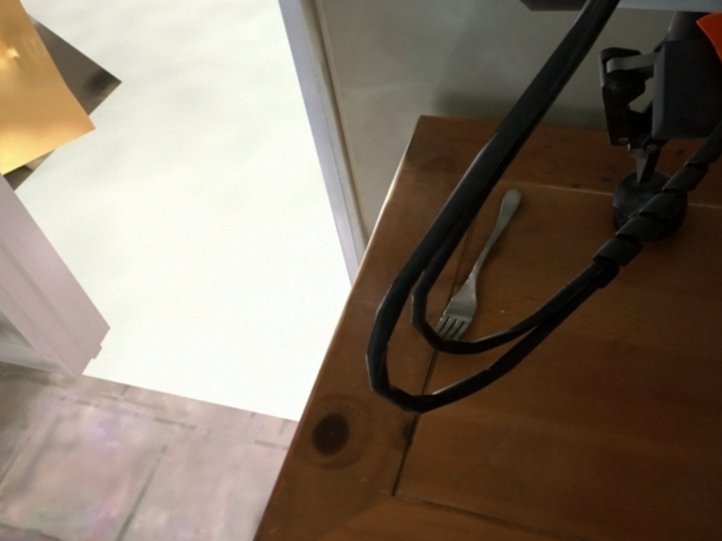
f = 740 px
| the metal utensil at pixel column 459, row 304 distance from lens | 23.2 inches. |
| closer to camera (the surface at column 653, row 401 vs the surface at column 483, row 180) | The surface at column 483, row 180. |
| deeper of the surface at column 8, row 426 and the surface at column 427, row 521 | The surface at column 8, row 426. |
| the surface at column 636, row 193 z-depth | 22.6 inches. |
